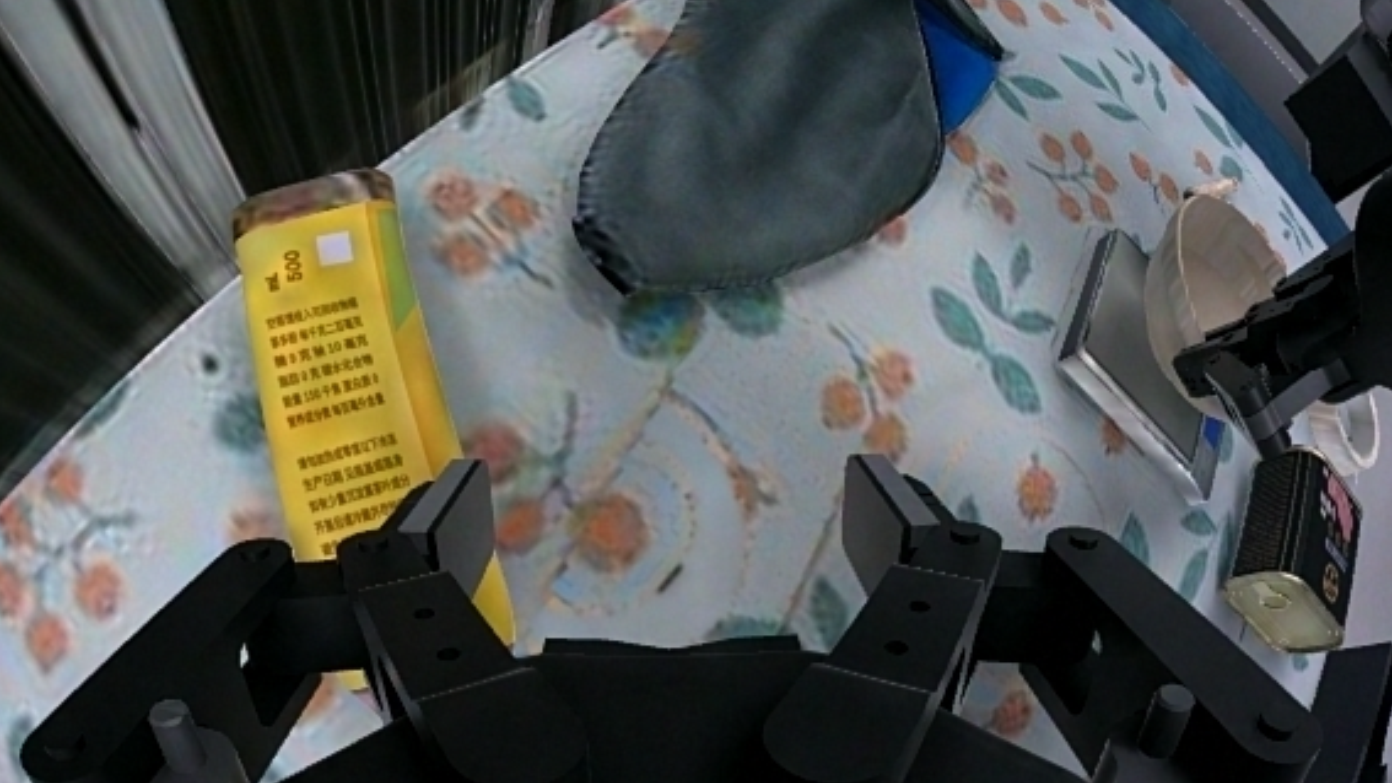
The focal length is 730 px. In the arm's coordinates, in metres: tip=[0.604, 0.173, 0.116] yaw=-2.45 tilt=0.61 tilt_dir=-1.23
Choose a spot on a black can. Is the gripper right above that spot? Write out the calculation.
Black can: at (1307, 499)
Where the gripper would land: (593, 544)
Offset right in the picture ~ 0.372 m
Offset up in the picture ~ -0.009 m (measured parallel to the ground, though from here the point appears above the landing spot)
Picture right, in the arm's axes = (cos(yaw), sin(yaw)) = (cos(-2.45), sin(-2.45)) = (-0.770, -0.638)
Picture up, in the arm's axes = (-sin(yaw), cos(yaw)) = (0.638, -0.770)
Move = offset right * picture right + offset up * picture up = 0.372 * (-0.770, -0.638) + (-0.009) * (0.638, -0.770) = (-0.292, -0.230) m
Goal = tip + move = (0.604, 0.173) + (-0.292, -0.230) = (0.312, -0.057) m
Length of the move = sqrt((-0.292)**2 + (-0.230)**2) = 0.372 m
Lined up (within 0.02 m)? 0.372 >= 0.02, so no
